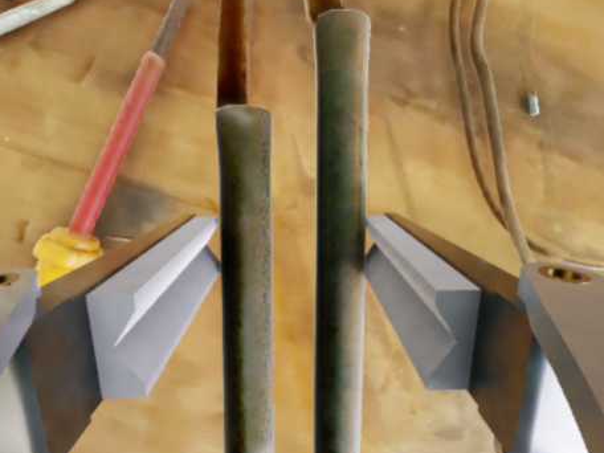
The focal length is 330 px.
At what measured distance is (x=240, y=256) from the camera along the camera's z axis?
109 mm

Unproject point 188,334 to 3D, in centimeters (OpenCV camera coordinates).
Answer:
(-5.5, 5.3, 16.5)

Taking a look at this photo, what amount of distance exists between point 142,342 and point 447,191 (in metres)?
0.148

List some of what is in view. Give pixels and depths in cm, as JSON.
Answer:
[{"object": "brown cable", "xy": [497, 146], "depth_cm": 12.3}, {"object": "black handled pliers", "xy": [345, 174], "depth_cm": 10.6}]

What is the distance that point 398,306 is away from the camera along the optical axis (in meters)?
0.080

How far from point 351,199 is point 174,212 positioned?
9.4 cm

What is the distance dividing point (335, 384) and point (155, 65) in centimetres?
14.7

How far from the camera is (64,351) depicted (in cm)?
4.9

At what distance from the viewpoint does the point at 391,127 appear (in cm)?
16.1

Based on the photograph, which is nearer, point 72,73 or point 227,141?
point 227,141

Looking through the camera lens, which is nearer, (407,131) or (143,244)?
(143,244)

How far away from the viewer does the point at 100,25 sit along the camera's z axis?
0.155 metres

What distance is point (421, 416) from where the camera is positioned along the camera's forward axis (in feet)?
0.559

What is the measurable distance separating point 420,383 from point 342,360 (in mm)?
83

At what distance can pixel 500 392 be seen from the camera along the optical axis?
0.050 m

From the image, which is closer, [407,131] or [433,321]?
[433,321]

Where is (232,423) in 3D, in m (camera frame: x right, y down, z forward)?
(-0.023, 0.066, 0.113)

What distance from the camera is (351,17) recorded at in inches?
4.07
